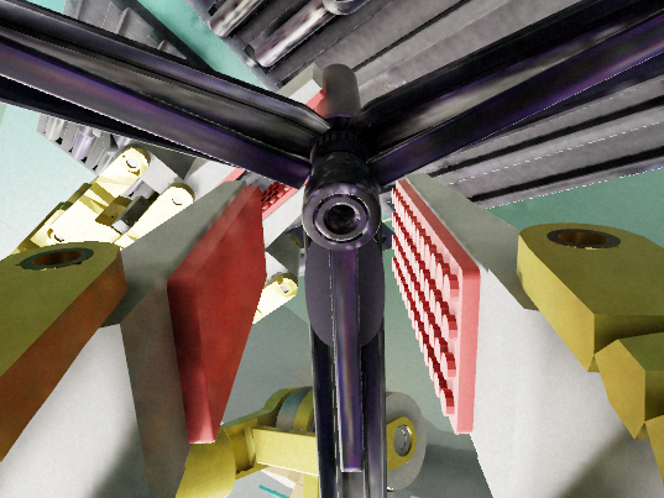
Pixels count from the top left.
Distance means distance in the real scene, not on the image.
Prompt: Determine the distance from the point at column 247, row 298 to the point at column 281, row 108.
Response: About 5.9 centimeters.

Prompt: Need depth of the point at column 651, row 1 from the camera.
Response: About 9.6 centimeters.

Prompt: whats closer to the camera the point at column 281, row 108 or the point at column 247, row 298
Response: The point at column 247, row 298.

